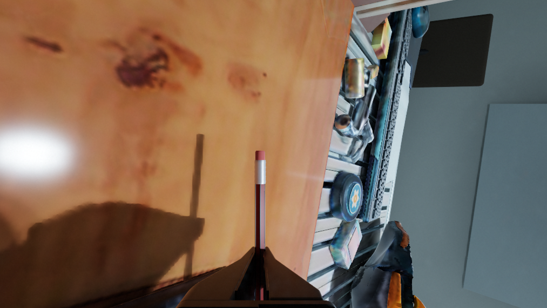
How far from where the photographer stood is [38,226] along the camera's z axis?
0.416 feet

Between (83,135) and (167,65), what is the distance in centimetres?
6.4

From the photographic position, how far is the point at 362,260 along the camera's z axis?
0.56 metres

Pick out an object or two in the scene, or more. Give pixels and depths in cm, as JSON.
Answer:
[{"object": "small box", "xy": [345, 251], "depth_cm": 40.9}, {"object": "silver metal fitting", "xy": [348, 129], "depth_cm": 36.9}, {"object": "metallic cylinder", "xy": [352, 75], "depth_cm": 37.1}, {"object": "round black disc", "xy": [346, 200], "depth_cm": 39.6}, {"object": "black keyboard", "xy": [398, 47], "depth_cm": 49.1}]

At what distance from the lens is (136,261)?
0.17 metres

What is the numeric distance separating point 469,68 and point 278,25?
1.54 m

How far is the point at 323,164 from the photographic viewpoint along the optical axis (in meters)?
0.36

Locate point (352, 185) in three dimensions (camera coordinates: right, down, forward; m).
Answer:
(0.123, 0.048, 0.411)

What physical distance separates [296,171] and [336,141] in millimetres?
116

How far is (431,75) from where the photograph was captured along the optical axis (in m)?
1.46

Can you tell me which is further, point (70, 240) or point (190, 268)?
point (190, 268)

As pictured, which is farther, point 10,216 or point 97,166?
point 97,166

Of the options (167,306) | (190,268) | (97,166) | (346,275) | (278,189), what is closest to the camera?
(97,166)

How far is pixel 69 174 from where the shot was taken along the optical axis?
0.13 meters

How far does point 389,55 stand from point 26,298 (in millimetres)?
560

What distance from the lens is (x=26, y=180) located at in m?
0.12

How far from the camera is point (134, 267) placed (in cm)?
16.7

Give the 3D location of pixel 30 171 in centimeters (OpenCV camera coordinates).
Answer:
(-11.2, 0.8, 12.2)
